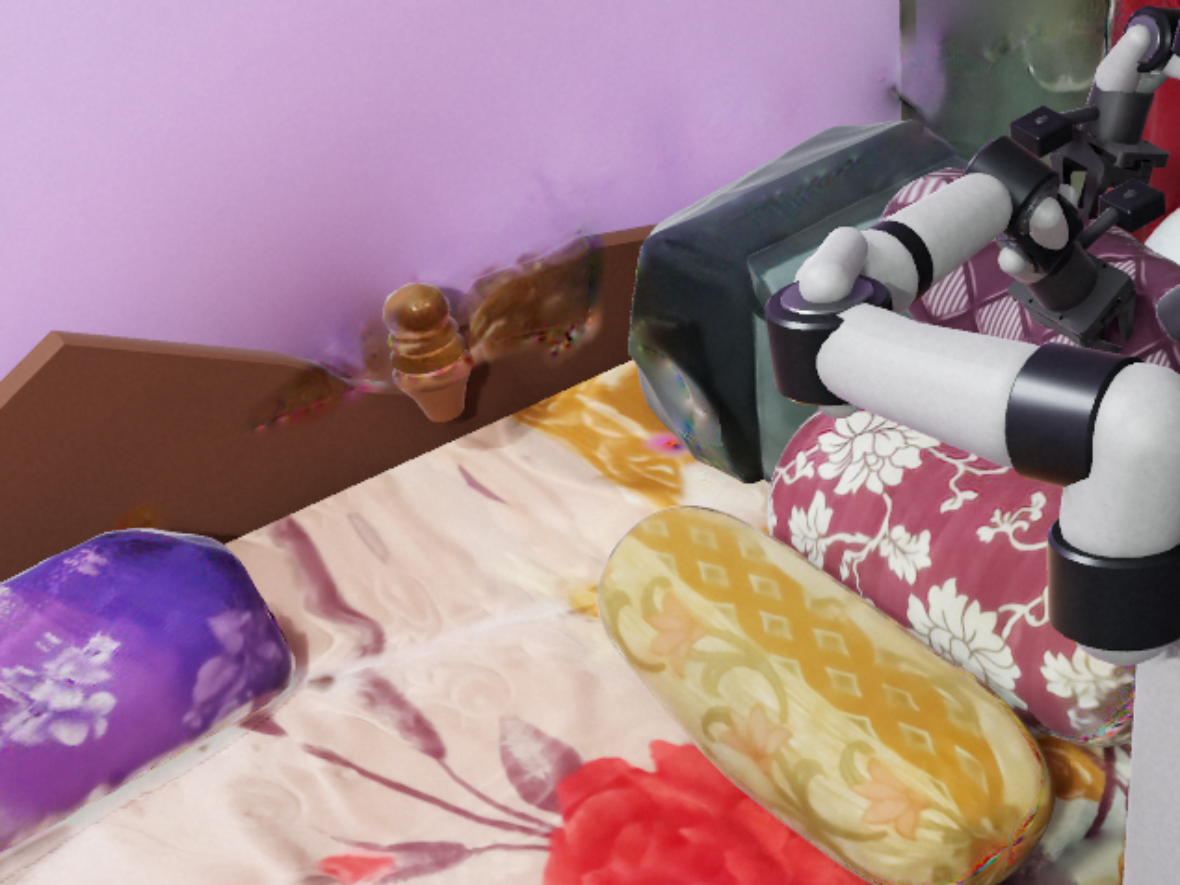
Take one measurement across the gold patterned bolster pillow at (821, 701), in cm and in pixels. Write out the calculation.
Actual size ≈ 20.2 cm
Opposite edges: (754, 799), (884, 611)
Apparent size = √((884 − 754)² + (799 − 611)²) = 229 px
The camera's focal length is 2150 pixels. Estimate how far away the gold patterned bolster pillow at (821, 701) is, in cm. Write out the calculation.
Depth = focal length × actual size ÷ apparent size = 2150 × 20.2 ÷ 229 = 189.7 cm
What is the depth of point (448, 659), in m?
2.014
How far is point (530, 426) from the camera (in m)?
2.384
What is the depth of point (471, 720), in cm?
195.6
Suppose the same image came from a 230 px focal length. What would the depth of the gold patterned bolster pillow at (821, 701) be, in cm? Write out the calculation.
Depth = focal length × actual size ÷ apparent size = 230 × 20.2 ÷ 229 = 20.3 cm
